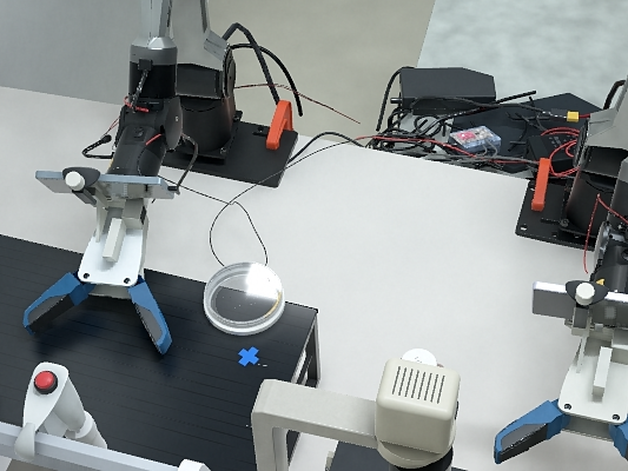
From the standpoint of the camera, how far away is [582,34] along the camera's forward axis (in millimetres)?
1939

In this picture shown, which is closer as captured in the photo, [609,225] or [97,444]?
[97,444]

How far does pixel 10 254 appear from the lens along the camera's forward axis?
1.387 metres

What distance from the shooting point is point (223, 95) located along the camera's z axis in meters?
1.583

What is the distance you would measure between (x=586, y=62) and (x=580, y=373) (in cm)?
84.1

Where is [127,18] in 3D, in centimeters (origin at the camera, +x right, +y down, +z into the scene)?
(-39.8, -46.5, 246.2)

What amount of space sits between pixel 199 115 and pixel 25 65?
20.67 inches

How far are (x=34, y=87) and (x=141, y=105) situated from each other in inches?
29.15

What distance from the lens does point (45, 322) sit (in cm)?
129.4

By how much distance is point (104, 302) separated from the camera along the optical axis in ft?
4.389

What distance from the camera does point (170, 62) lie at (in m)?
1.359

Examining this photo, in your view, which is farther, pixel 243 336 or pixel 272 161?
pixel 272 161

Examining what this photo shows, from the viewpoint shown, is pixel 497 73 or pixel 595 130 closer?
pixel 595 130

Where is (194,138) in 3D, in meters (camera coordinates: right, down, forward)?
(-0.169, -0.138, 1.636)

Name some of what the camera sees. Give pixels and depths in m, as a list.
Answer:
- petri dish lid (225, 302): 1.308 m
- dark grey box (455, 87): 1.802 m
- pipette controller (60, 403): 0.959 m

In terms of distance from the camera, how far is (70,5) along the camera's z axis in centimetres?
213.6

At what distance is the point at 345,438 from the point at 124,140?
20.88 inches

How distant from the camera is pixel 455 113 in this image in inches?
68.80
